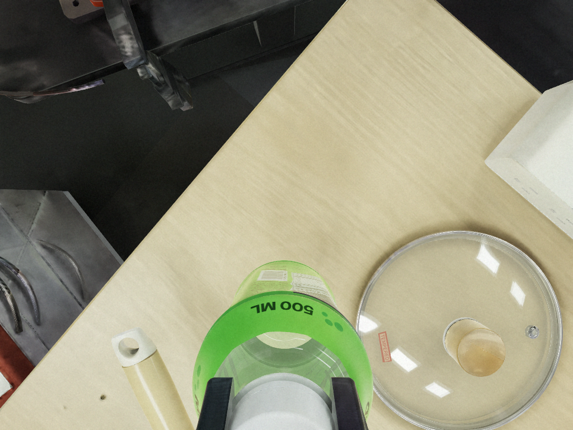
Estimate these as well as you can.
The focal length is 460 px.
**how much to nudge the hand left or right for the glass pan lid at column 479, row 370
(1) right 5.6 in
(2) left 5.6 in**
(1) right 5.6 in

**Is the white saucepan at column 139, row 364 left or right of the gripper, and by how much?
(1) right 3.8 in
(2) left 3.8 in**
(2) left 3.8 in

**Report the distance the glass pan lid at column 479, row 370 lies ahead of the fingertips along the gripper's heading.
(1) 1.7 in
(2) 6.8 in
(3) 3.4 in
(4) 0.9 in**
(2) 6.8 in

